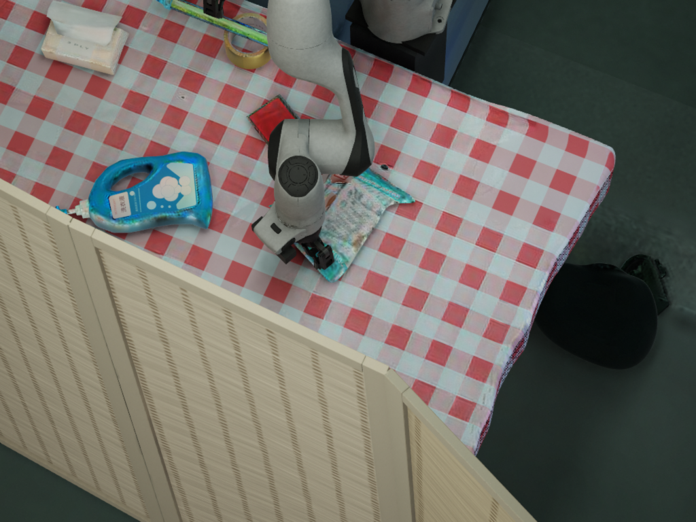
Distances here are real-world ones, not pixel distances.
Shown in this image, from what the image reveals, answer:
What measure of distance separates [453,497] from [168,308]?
1.661 ft

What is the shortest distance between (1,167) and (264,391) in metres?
1.013

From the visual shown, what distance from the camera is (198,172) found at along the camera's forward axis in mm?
4529

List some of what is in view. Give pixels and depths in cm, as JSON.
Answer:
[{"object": "tissue packet", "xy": [112, 49], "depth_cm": 462.8}, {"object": "blue detergent bottle", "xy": [184, 183], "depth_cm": 452.0}]

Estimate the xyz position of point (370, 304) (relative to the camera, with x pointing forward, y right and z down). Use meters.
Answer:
(4.477, 0.042, 0.079)

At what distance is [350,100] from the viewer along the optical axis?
13.752ft

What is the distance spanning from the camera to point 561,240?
4.519 m

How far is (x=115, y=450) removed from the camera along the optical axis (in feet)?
15.133

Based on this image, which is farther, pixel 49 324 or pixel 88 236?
pixel 49 324

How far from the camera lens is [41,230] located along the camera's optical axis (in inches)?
141.63

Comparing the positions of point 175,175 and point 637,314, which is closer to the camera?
point 175,175

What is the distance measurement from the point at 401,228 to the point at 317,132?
350mm

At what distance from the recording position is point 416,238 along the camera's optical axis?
14.842ft

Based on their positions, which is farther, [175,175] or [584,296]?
[584,296]

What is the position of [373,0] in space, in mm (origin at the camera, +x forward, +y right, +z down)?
(4598, 48, -488)

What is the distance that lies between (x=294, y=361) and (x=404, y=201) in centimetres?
101.5

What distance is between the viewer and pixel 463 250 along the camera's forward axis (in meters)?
4.514

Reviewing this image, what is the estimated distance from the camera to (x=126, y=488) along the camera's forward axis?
485.8 cm
